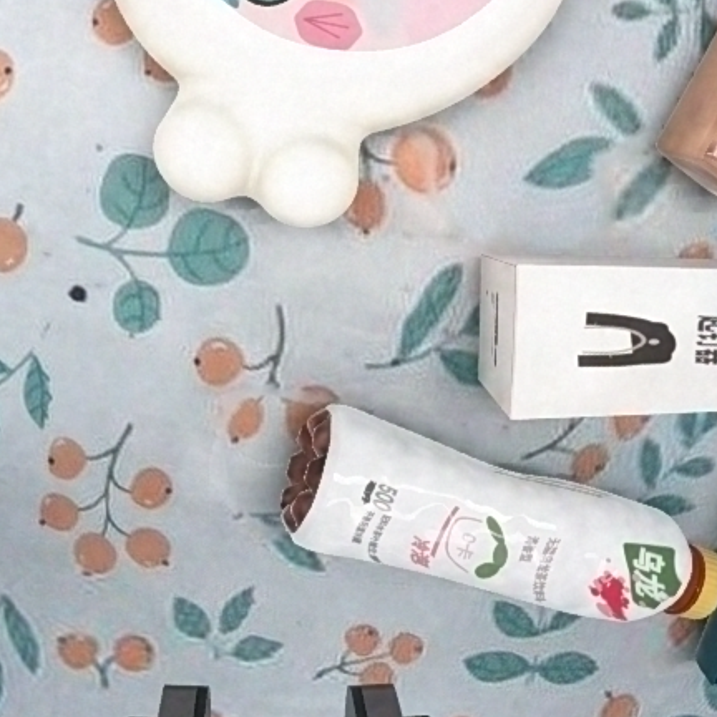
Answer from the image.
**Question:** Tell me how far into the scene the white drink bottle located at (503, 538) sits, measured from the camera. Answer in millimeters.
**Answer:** 343mm

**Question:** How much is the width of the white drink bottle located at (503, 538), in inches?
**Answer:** 2.0in

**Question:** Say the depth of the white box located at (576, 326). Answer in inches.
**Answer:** 12.3in

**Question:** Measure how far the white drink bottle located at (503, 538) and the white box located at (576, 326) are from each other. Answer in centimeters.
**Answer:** 9.4cm

